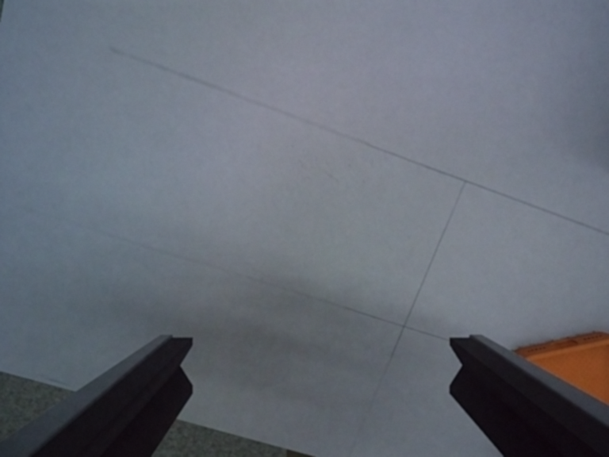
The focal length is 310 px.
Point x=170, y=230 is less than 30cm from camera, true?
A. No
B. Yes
B. Yes

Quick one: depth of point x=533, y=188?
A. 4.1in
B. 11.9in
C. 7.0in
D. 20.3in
C. 7.0in

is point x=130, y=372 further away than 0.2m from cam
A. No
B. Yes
A. No

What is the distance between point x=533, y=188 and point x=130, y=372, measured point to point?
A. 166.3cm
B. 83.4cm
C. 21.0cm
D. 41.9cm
C. 21.0cm

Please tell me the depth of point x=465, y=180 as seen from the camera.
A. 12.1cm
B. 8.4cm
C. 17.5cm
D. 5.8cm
C. 17.5cm

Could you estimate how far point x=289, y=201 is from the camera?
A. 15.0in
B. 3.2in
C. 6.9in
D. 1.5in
C. 6.9in

